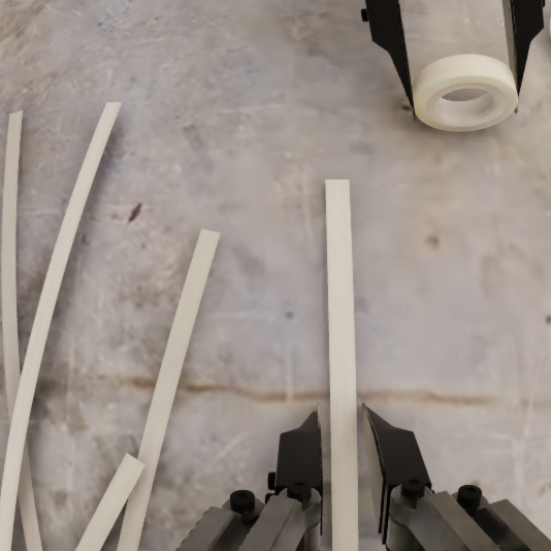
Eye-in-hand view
### Of the spot at (182, 365) and the spot at (11, 138), which sits deeper in the scene? Use a full sentence.
Ranking the spot at (182, 365) and the spot at (11, 138) by depth, the farther comes out as the spot at (11, 138).

### What's the distance to the white tape roll seen at (430, 94) from the camera position in metres? Use a full sentence.
The white tape roll seen at (430, 94) has a depth from the camera of 0.182 meters.

### Let me know the depth of the spot at (446, 544). (in metres) Use a full sentence.
The range from the camera to the spot at (446, 544) is 0.092 meters.

### Next, the distance between the spot at (11, 138) and the white tape roll seen at (430, 94). (in metres) Use a full sentence.
A string stretched from the spot at (11, 138) to the white tape roll seen at (430, 94) would measure 0.178 meters.

### At what distance from the camera does the spot at (33, 383) appear in metres? Use a full sentence.
The spot at (33, 383) appears at a camera distance of 0.177 meters.

